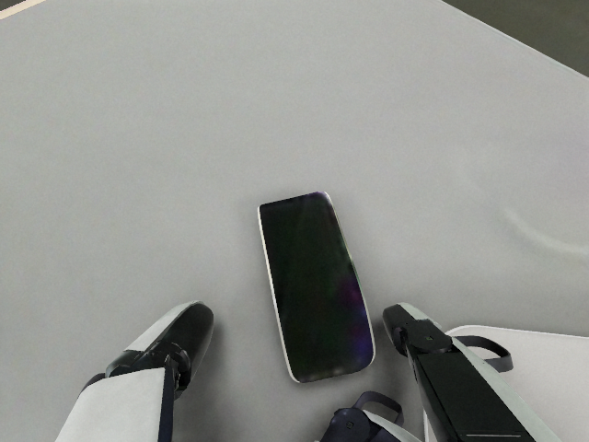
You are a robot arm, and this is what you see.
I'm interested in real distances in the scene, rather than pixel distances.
what is distance between pixel (296, 295) and pixel (484, 267)
Tell me briefly.
Approximately 14.2 centimeters.
From pixel (261, 170), how far is pixel (557, 277)? Tell me briefly.
23.6 centimeters
Pixel (557, 277) vs pixel (56, 433): is the first one farther from the camera?
yes
Which object has the greater depth, pixel (296, 295) or pixel (497, 145)? Answer in a sentence.
I think pixel (497, 145).
Judging from the image, how far is pixel (117, 129) from pixel (497, 145)? Tell me briefly.
Approximately 34.8 centimeters.
Tell me if pixel (484, 267) is nearer to the camera than 8 centimeters.
no
